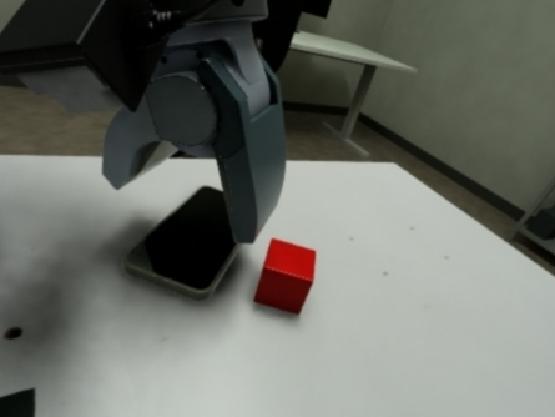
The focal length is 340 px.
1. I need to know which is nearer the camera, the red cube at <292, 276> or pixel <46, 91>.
Looks like pixel <46, 91>.
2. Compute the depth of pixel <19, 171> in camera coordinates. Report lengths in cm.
Pixel <19, 171> sits about 34.7 cm away.
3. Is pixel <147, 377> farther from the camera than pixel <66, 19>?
yes
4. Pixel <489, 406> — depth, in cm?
24.8 cm.
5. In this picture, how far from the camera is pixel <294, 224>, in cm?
It's about 39.0 cm away.
